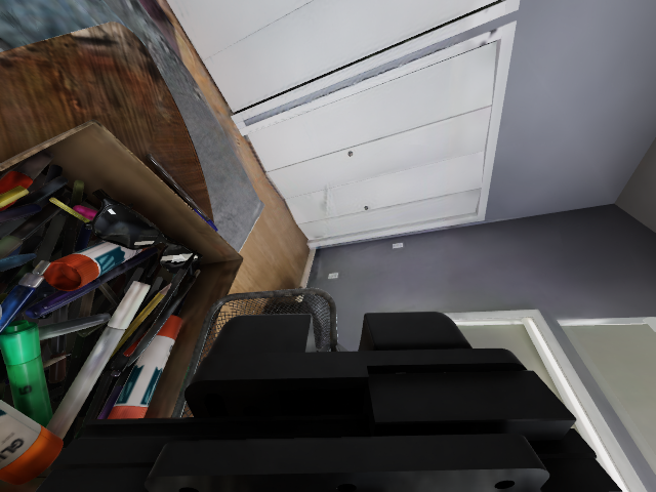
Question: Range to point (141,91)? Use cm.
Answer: Depth: 32.2 cm.

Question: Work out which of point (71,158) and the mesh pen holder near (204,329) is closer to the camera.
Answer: The mesh pen holder near (204,329) is nearer.

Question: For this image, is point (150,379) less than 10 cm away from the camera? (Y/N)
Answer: N

